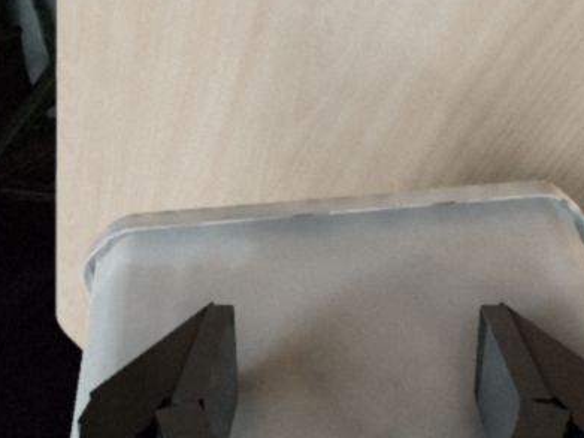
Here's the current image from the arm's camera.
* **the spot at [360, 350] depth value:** 180 millimeters
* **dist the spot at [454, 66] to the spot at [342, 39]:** 56 millimeters
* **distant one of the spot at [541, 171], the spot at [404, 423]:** the spot at [541, 171]
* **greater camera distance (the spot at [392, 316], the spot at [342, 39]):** the spot at [342, 39]
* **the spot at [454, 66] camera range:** 261 millimeters
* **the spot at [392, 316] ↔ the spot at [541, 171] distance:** 117 millimeters
